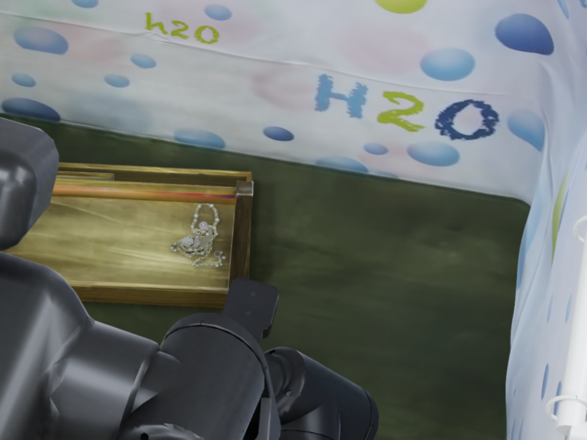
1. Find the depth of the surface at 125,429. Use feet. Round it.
The camera sees the surface at 125,429 at a depth of 5ft.
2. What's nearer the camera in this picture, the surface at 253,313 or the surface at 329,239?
Measured from the camera, the closer of the surface at 253,313 and the surface at 329,239 is the surface at 253,313.
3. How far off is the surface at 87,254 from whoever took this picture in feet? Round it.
Judging by eye, the surface at 87,254 is 8ft from the camera.
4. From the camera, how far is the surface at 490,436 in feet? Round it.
From where the picture was taken, the surface at 490,436 is about 8ft away.
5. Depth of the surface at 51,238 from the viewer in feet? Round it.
The distance from the camera to the surface at 51,238 is 8ft.
